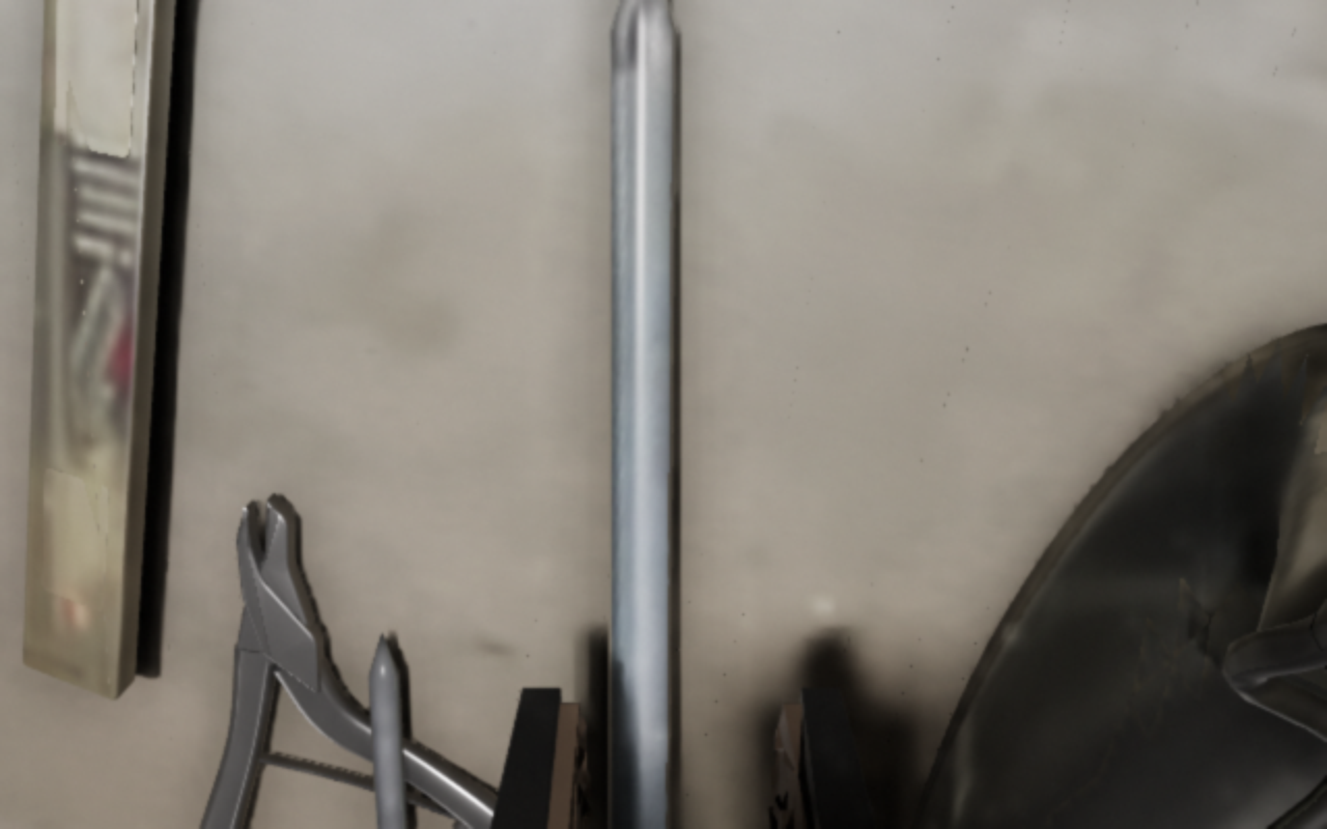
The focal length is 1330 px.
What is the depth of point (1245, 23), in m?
0.157
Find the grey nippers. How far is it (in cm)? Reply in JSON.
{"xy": [276, 633], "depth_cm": 16.9}
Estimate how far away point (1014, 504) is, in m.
0.170
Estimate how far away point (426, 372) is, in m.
0.166
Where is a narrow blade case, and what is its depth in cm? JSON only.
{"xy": [102, 357], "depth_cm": 15.5}
